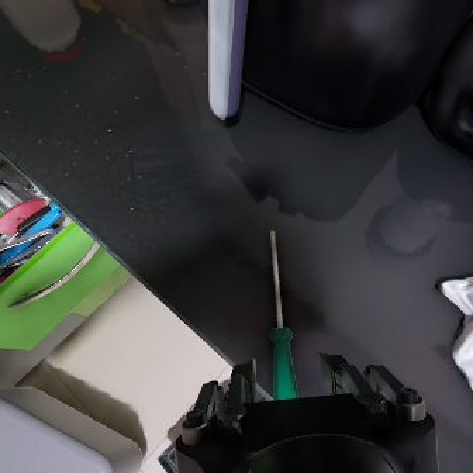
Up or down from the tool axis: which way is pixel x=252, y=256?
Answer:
up
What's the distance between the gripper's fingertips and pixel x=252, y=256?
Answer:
116 millimeters
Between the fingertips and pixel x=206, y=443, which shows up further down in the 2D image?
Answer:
pixel x=206, y=443
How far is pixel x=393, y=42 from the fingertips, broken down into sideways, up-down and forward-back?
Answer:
right: 89 millimeters / up: 246 millimeters / forward: 31 millimeters
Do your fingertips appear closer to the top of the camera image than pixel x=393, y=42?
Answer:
no
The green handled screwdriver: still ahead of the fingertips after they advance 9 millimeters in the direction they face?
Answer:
yes
